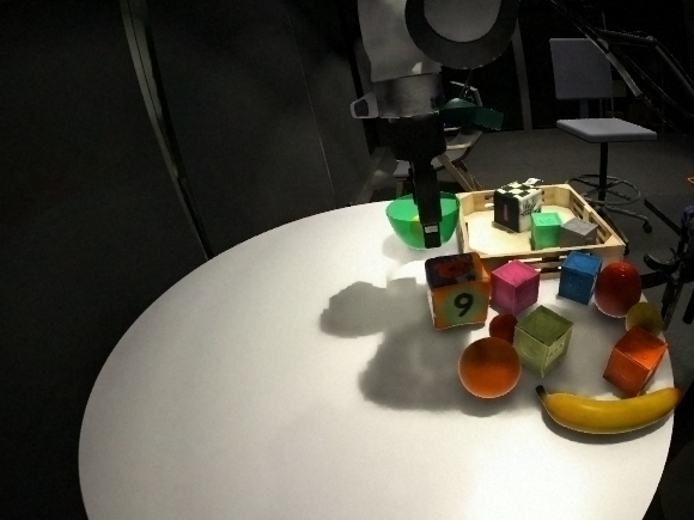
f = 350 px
Query: Which has the larger depth value, the multicoloured activity cube at (448, 280) or the swivel chair at (615, 130)?
Result: The swivel chair.
Query: Measured from the camera, is the blue cube at (582, 268) farther than the light green cube at (534, 338)?
Result: Yep.
Query: Which is farther out, the pink cube at (509, 293) or the banana at (612, 417)?
Result: The pink cube.
Query: i need the depth for the spot at (536, 299)
Answer in millimetres.
Result: 466 mm.
Query: Estimate depth: the red apple at (609, 294). Answer in millimetres.
Result: 369 mm.
Query: Compared to the red-orange toy cube at (638, 350), how much farther from the lens is the spot at (397, 270) in millimetres?
Result: 362 mm.
Query: depth from camera for the spot at (176, 262)
Answer in millimetres.
Result: 994 mm.
